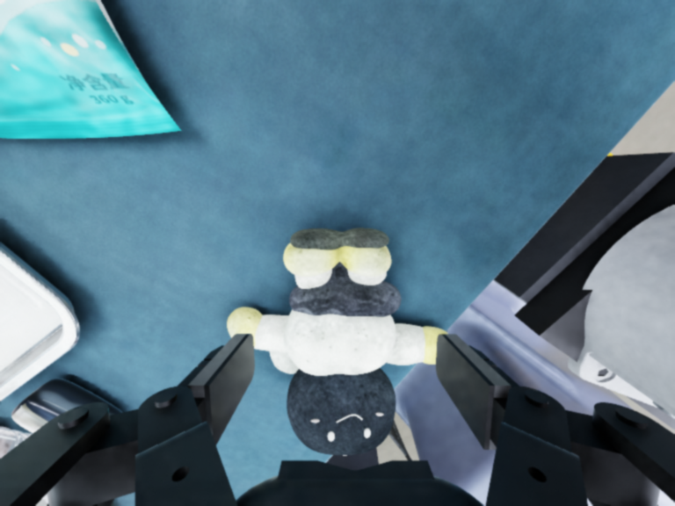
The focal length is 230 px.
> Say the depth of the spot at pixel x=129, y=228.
roughly 182 mm
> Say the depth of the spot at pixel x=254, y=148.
roughly 163 mm
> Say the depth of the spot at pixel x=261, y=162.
roughly 166 mm
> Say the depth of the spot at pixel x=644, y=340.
roughly 147 mm
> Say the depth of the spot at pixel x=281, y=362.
roughly 201 mm
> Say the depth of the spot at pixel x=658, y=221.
roughly 152 mm
